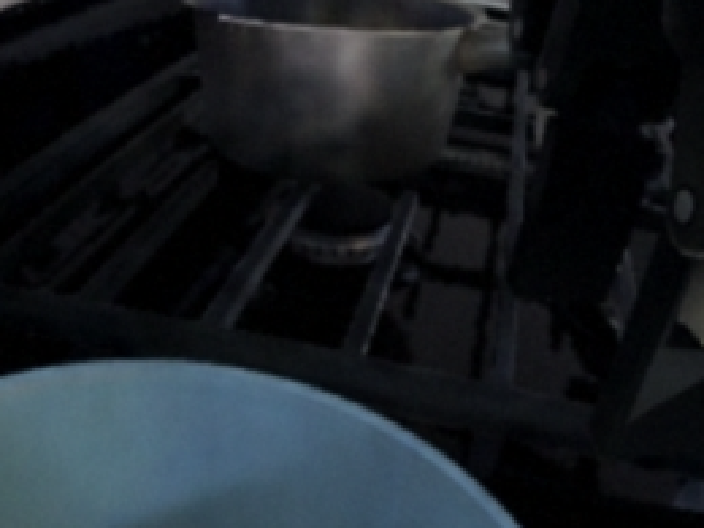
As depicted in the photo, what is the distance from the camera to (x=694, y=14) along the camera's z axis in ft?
0.277

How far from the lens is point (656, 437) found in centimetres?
11.5

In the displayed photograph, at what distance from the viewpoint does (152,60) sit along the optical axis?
568 millimetres

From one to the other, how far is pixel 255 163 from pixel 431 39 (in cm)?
10.2

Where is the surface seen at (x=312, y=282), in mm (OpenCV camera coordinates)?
(-21, 10, 406)

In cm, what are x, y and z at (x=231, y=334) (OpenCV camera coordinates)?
(-4.0, 2.3, 25.4)

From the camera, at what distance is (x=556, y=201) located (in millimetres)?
146

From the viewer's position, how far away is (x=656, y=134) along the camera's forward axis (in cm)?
51.4

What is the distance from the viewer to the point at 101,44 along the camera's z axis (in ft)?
1.621

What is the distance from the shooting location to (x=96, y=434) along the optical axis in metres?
0.093

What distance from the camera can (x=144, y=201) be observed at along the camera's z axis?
48.5cm
